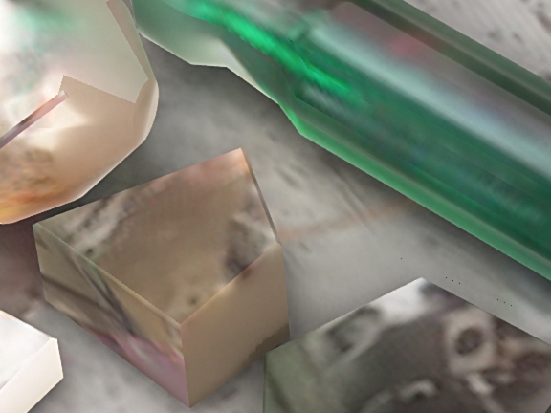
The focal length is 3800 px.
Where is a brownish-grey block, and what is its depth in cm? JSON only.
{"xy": [166, 264], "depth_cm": 55.3}
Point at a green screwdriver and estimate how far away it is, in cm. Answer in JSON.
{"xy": [359, 99], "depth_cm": 57.0}
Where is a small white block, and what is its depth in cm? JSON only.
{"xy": [12, 368], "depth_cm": 55.8}
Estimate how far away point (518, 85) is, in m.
0.56
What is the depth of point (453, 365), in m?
0.56
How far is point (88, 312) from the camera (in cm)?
56.8
